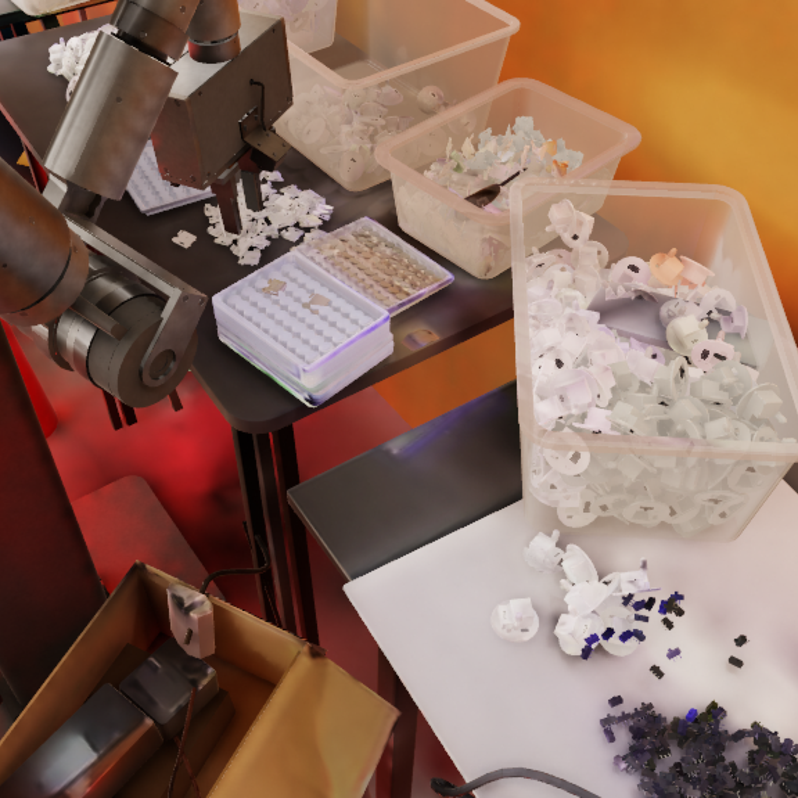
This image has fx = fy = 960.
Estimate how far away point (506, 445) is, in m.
0.791
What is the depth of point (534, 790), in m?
0.589
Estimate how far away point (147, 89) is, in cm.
66.9
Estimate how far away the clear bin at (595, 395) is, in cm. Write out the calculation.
Physical size: about 20.0 cm
Opposite edges: (516, 364), (797, 352)
Apparent size = sqrt((797 - 516)^2 + (364 - 352)^2) = 281 px
Depth = focal length * physical size / apparent size = 960 * 20.0 / 281 = 68.3 cm
